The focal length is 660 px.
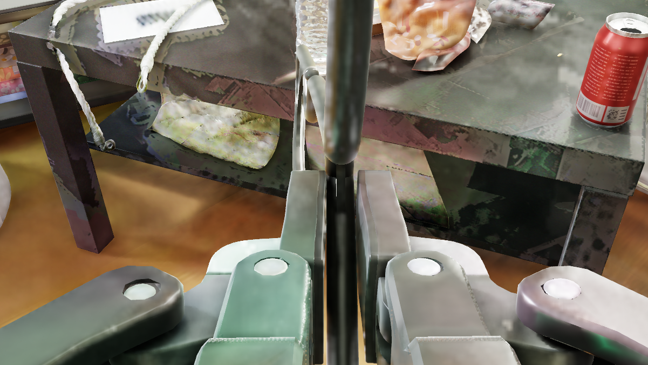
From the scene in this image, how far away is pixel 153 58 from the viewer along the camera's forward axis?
93.1 centimetres

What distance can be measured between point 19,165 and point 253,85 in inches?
32.79

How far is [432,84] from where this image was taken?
0.88 metres

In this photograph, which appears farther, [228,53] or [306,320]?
[228,53]

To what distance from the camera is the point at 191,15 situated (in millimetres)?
1037

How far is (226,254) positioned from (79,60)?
37.42 inches

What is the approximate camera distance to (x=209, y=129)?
3.843 feet

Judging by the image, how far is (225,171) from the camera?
111.4cm

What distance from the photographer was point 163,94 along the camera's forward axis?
4.145 feet

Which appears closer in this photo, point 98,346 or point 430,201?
point 98,346

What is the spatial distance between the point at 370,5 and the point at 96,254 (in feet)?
4.11

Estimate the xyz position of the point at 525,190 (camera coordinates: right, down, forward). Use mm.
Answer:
(330, 14, 1081)

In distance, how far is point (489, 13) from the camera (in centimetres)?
101.2

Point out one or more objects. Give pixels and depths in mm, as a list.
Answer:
- black clothes hanger (342, 140): 102 mm
- red soda can (618, 76): 753 mm
- white rope (145, 60): 899 mm
- crumpled wrapper (529, 11): 978 mm

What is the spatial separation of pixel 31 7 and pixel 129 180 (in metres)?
0.47

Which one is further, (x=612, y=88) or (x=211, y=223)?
(x=211, y=223)

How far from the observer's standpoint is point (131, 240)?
4.197ft

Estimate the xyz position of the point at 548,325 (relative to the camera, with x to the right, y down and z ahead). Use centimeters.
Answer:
(3.0, 1.9, 8.9)
